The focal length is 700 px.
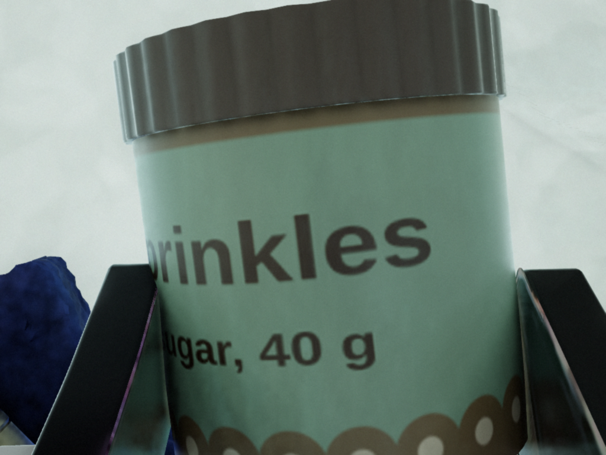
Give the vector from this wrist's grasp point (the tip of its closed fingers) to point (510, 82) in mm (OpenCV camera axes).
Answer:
(40, -43, 57)

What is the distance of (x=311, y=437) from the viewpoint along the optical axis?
0.071 metres

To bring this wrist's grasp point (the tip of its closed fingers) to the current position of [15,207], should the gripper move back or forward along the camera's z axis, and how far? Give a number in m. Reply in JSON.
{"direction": "forward", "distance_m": 0.055}

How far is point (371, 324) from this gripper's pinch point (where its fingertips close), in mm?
26

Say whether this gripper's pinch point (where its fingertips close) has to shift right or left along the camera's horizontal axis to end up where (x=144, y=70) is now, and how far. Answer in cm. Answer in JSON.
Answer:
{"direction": "left", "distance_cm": 2.2}

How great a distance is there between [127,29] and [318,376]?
0.109 m

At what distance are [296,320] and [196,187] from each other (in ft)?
0.057

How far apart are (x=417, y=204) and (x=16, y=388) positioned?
95 mm

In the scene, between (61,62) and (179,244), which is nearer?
(179,244)

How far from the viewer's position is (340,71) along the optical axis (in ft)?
0.218

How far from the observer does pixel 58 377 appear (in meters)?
0.132

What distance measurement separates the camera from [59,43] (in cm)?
15.1

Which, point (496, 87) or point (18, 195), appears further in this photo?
point (18, 195)

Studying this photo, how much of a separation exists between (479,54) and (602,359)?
3.5 cm

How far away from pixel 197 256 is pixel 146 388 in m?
0.016

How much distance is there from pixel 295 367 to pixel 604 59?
0.087 m

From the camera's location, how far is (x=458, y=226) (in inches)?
2.87

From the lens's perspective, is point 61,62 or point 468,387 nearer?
point 468,387

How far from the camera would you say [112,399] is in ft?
0.221

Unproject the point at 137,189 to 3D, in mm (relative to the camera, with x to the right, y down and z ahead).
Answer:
(-37, -8, 153)

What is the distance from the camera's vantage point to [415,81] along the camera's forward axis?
6.9cm

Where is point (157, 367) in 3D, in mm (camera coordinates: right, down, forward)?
(-17, 16, 81)

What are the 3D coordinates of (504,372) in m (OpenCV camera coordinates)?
(0.023, 0.016, 0.078)

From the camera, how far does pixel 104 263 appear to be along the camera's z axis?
15.3cm

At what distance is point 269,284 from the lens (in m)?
0.070
